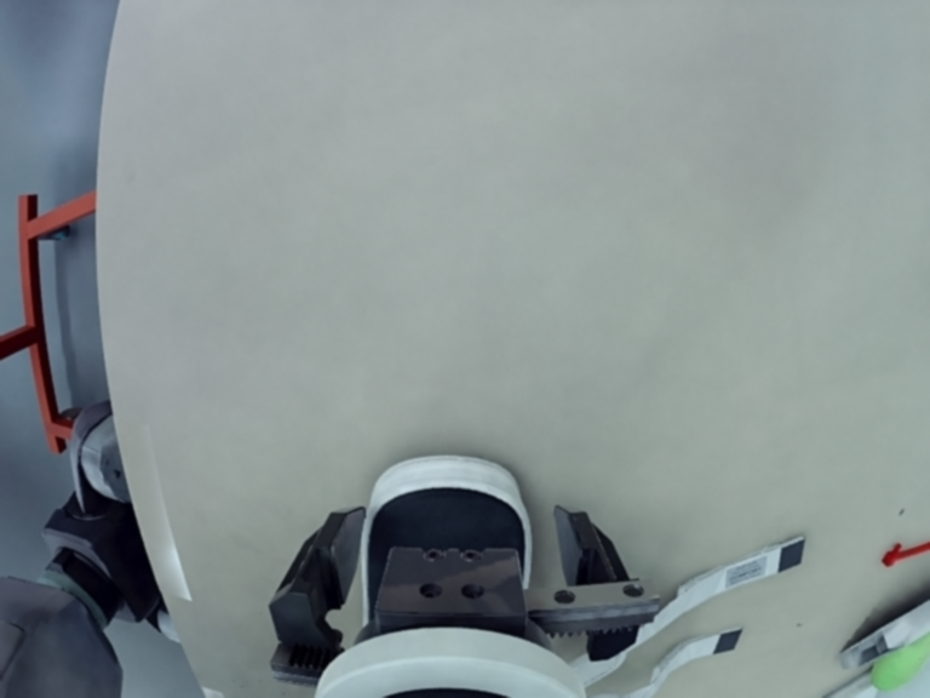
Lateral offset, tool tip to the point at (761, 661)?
right by 25.4 centimetres

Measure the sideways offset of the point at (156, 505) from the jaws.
left by 18.0 centimetres

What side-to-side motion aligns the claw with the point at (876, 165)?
right by 22.1 centimetres

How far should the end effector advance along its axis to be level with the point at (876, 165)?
0.5 centimetres

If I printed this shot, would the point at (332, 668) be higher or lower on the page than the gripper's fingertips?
lower

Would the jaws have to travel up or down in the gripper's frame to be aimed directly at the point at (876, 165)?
up

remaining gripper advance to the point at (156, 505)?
3.2 centimetres

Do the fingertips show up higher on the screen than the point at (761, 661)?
yes

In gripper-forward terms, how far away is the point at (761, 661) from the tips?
5.6 centimetres

